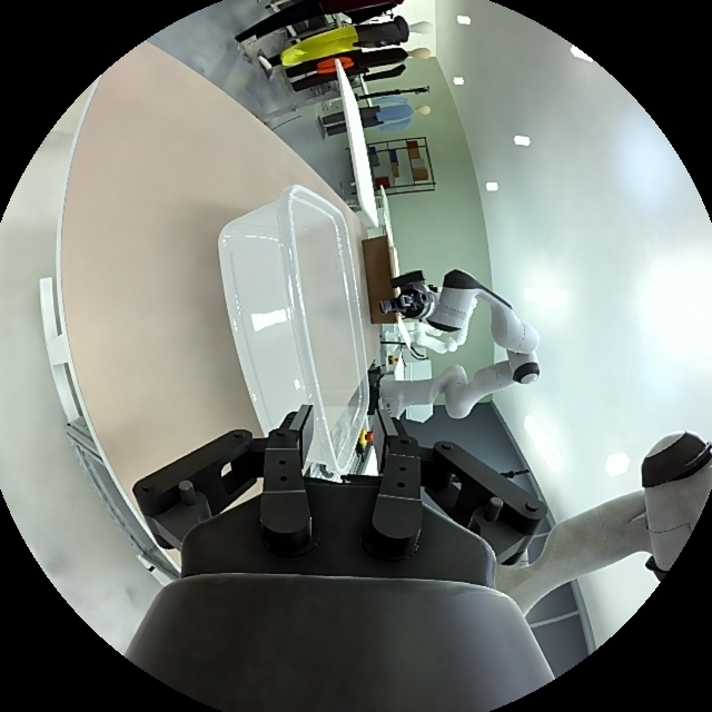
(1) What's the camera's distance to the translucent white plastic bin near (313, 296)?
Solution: ~410 mm
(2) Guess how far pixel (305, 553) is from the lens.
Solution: ~48 mm
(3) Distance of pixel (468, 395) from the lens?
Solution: ~975 mm
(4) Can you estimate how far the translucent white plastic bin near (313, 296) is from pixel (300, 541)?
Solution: ~391 mm
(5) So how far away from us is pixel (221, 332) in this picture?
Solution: ~250 mm
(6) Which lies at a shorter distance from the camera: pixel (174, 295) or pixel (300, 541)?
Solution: pixel (300, 541)
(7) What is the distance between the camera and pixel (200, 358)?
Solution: ~219 mm
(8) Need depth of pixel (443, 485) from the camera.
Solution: ~102 mm
